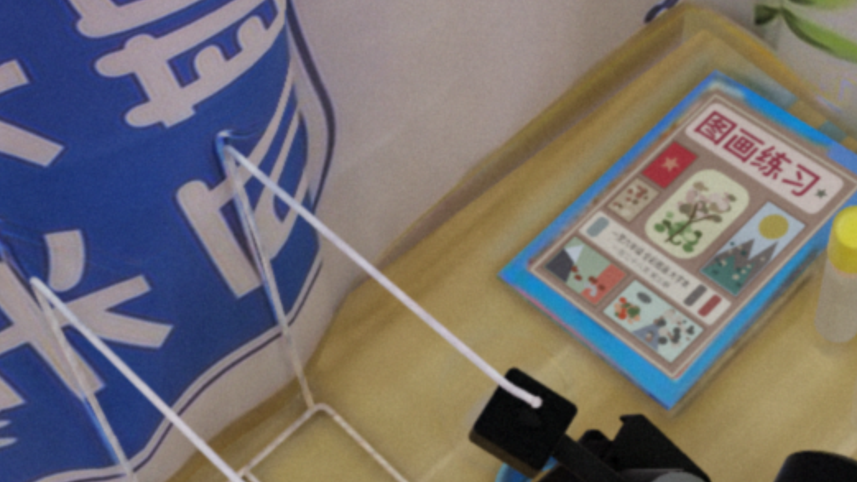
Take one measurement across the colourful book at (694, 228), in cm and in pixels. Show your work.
Actual size ≈ 13.8 cm
Opposite edges: (621, 157), (772, 304)
Size in pixels = √((772 − 621)² + (304 − 157)²) = 211 px
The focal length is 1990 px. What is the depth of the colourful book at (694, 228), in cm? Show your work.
Depth = focal length × actual size ÷ size in pixels = 1990 × 13.8 ÷ 211 = 130.2 cm
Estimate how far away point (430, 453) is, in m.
1.18
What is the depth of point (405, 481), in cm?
116.9
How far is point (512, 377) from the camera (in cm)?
102.2
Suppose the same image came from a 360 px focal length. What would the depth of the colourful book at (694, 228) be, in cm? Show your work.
Depth = focal length × actual size ÷ size in pixels = 360 × 13.8 ÷ 211 = 23.5 cm
